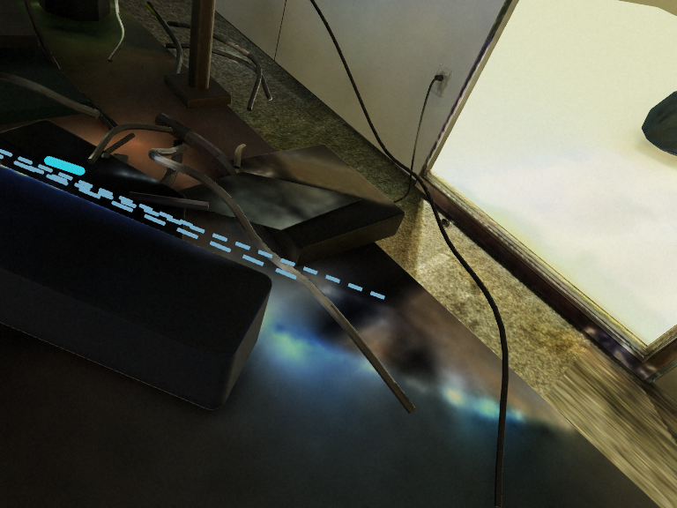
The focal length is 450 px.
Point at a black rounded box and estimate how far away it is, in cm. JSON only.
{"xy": [49, 276], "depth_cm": 23.0}
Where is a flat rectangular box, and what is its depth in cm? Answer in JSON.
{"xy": [338, 226], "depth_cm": 38.5}
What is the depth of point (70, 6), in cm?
55.1
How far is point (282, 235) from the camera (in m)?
0.371
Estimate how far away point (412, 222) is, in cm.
187.9
